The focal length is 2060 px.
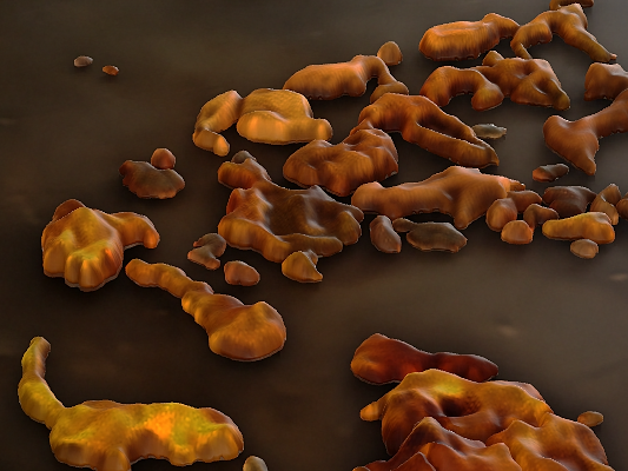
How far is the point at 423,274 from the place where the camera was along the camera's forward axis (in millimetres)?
479

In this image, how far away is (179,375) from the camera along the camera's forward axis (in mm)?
450

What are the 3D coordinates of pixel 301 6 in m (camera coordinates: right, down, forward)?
(-0.004, -0.064, 0.577)

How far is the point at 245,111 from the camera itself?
20.68 inches

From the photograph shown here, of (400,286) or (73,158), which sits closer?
(400,286)

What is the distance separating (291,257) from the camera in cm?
47.5

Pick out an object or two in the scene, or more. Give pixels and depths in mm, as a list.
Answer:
- orange food residue (323, 165): 504 mm
- fried food scrap (382, 241): 484 mm

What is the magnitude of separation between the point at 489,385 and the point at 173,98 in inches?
5.74

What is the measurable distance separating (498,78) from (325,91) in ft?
0.149

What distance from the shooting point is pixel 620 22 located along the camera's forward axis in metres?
0.570

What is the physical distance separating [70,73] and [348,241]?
106 millimetres

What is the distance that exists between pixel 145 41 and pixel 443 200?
11.1cm

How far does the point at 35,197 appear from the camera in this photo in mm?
503

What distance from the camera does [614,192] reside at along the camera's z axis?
49.7 centimetres

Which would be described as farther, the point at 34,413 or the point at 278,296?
the point at 278,296

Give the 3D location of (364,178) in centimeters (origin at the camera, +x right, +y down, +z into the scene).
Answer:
(1.2, -1.4, 50.3)

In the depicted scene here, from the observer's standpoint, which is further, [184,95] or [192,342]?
[184,95]

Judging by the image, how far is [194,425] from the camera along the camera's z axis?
0.428m
